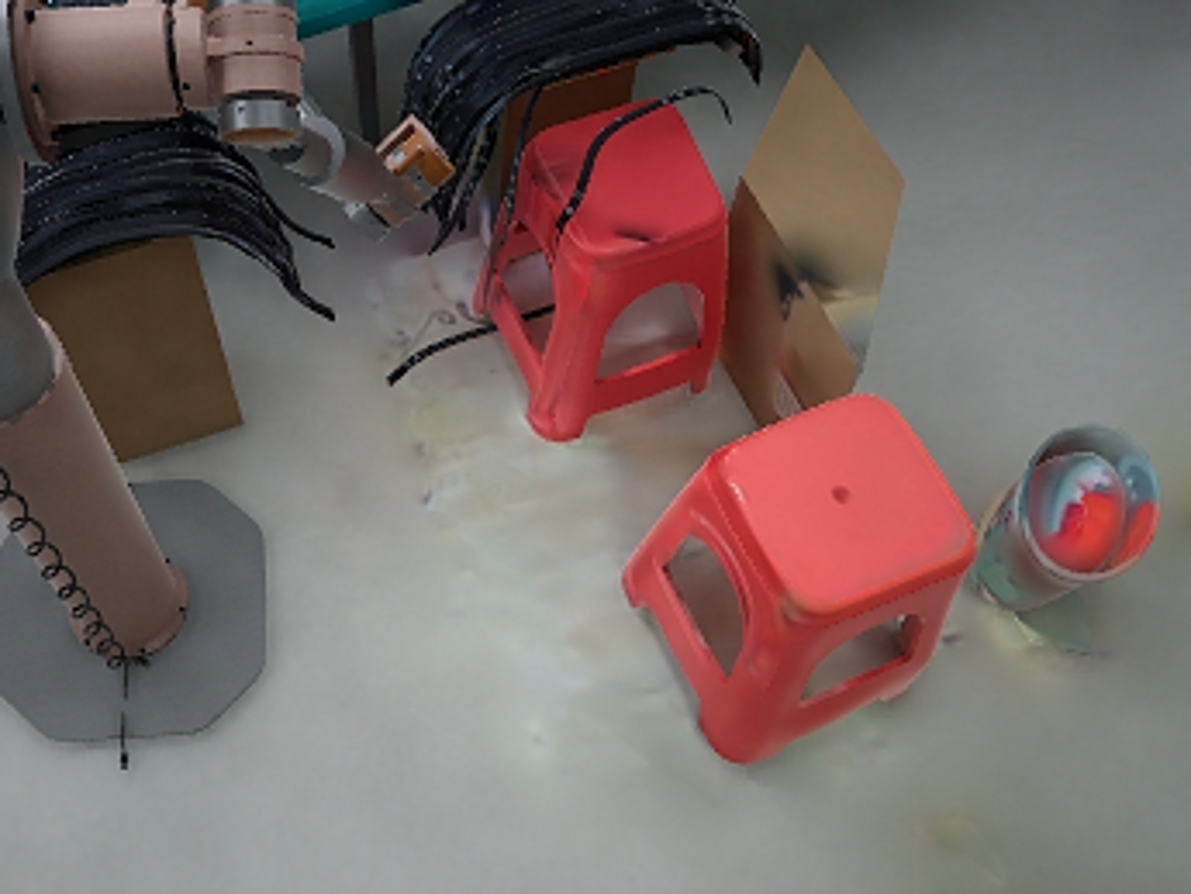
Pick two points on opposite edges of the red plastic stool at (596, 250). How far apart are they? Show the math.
True size ≈ 52.5 cm
Edge pixels: (551, 127), (651, 396)
Size in the image = √((651 − 551)² + (396 − 127)²) = 287 px
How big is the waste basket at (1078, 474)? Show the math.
True size ≈ 35.2 cm
Edge pixels: (991, 602), (1144, 448)
Size in the image = √((1144 − 991)² + (602 − 448)²) = 217 px
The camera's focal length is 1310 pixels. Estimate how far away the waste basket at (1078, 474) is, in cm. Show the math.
Distance = focal length × true size ÷ size in the image = 1310 × 35.2 ÷ 217 = 212.5 cm
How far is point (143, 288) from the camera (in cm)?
201.3
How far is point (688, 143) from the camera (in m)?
2.148
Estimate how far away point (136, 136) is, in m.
1.919
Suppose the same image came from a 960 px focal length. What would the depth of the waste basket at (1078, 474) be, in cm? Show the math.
Distance = focal length × true size ÷ size in the image = 960 × 35.2 ÷ 217 = 155.7 cm
